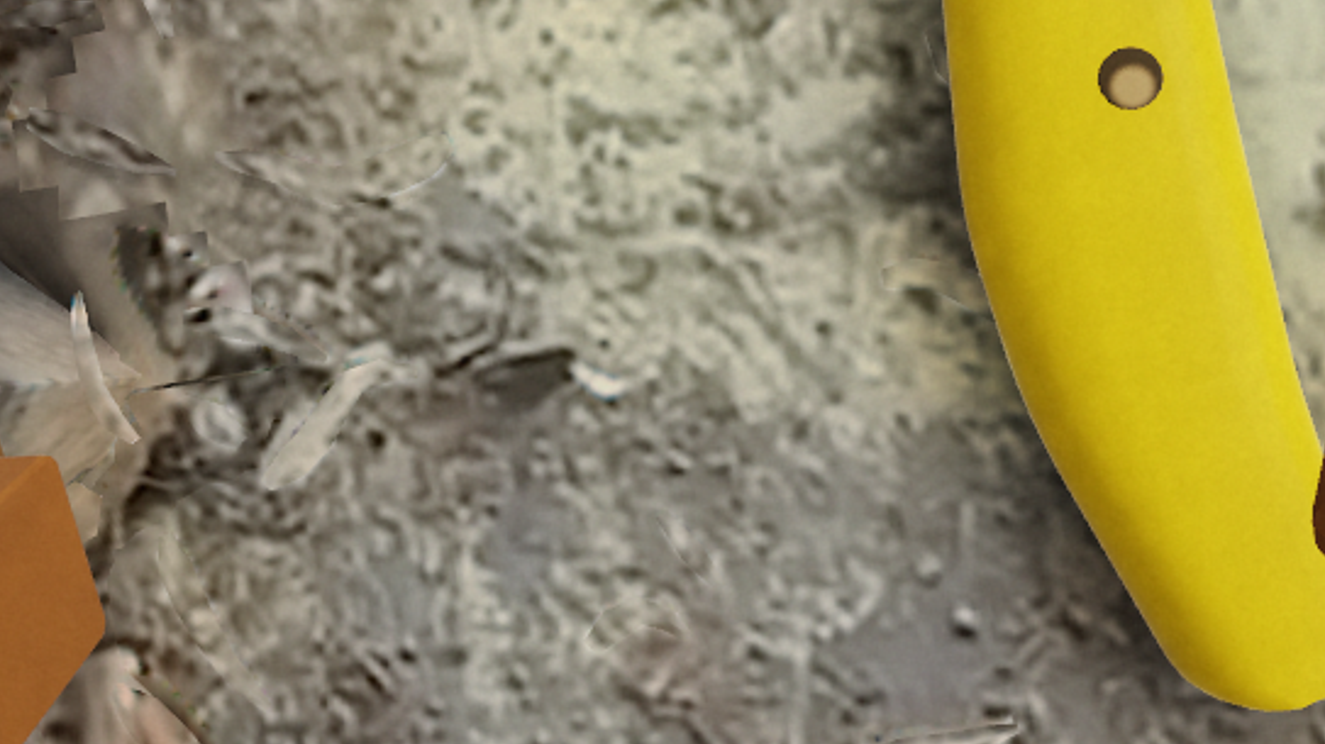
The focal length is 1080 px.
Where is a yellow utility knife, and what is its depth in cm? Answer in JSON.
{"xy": [1138, 164], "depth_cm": 11.8}
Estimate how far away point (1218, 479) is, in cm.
11.5
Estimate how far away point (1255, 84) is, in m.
0.134
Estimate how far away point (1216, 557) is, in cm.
11.5
